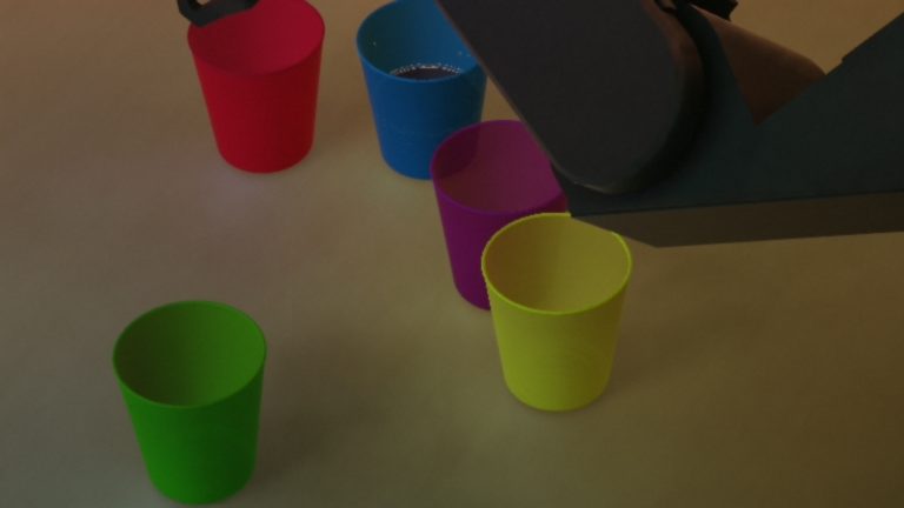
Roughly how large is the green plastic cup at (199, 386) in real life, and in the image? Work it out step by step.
Real size ≈ 10.1 cm
Edges: (172, 303), (235, 492)
Apparent size = √((235 - 172)² + (492 - 303)²) = 199 px
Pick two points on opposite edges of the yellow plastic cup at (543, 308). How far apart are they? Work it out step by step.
Real size ≈ 6.9 cm
Edges: (488, 297), (618, 324)
Apparent size = √((618 - 488)² + (324 - 297)²) = 133 px
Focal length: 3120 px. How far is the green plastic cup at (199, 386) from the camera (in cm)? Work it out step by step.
Depth = focal length · real size / apparent size = 3120 · 10.1 / 199 = 158.4 cm
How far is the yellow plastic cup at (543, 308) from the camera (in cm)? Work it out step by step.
Depth = focal length · real size / apparent size = 3120 · 6.9 / 133 = 161.9 cm
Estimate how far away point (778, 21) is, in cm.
186.2
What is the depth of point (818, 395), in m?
1.626
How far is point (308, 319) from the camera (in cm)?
167.9
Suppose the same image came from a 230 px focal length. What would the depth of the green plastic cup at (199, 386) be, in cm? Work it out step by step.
Depth = focal length · real size / apparent size = 230 · 10.1 / 199 = 11.7 cm
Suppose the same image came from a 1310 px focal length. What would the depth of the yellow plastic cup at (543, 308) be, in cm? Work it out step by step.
Depth = focal length · real size / apparent size = 1310 · 6.9 / 133 = 68.0 cm
